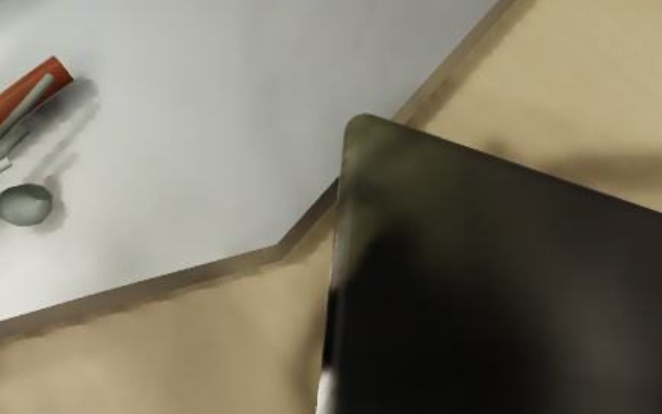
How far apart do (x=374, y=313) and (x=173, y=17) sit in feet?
0.316

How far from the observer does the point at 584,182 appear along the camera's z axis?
0.213 m

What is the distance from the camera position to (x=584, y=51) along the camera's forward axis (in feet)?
0.736

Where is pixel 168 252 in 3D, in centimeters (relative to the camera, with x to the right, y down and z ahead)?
(-3.4, 1.0, 19.8)

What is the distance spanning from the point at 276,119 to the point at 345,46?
2.4cm

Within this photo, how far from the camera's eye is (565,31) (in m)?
0.226

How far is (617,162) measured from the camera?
0.214 metres

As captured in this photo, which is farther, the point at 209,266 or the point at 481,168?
the point at 209,266

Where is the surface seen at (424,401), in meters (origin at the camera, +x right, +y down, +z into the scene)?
(0.016, 0.032, 0.153)

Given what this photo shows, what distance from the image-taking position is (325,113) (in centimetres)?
20.7

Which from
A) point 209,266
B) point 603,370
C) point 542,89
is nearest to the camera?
point 603,370

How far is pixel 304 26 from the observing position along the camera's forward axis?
215mm

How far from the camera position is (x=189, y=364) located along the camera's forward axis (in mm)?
202

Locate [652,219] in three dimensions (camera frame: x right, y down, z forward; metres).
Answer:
(0.057, 0.002, 0.162)

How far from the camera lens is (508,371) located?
0.507 feet

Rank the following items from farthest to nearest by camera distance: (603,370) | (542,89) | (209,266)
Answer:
(542,89) > (209,266) > (603,370)

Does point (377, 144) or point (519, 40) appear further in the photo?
point (519, 40)

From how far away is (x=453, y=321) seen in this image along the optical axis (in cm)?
15.8

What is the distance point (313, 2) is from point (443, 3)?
1.21 inches

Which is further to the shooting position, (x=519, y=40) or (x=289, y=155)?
(x=519, y=40)

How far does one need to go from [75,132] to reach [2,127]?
0.062 ft

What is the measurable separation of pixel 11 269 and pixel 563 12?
143 millimetres

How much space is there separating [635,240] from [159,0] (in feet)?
0.404
